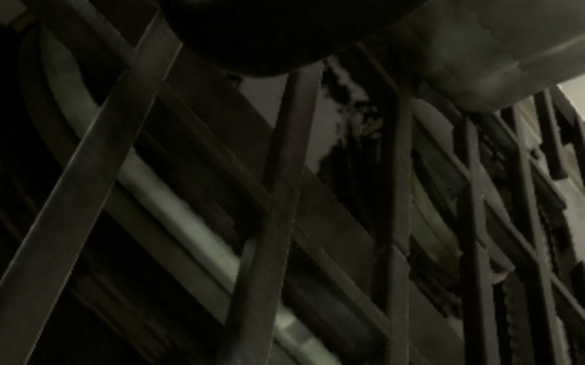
Looking through the camera, pixel 389,81 is about 41 cm away.
Seen from the camera, pixel 156,315 lies at a depth of 31 cm.
The distance between the camera and pixel 396,182 comes out to 36 cm.
Measured in 3D, the distance from pixel 8,109 to pixel 404,100 is 16 cm.
A straight line from pixel 389,81 to pixel 156,315 would be 15 cm long.
In the depth comparison of pixel 68,225 and pixel 404,100, the closer one is pixel 68,225.
In camera coordinates, pixel 8,109 has a depth of 31 cm.
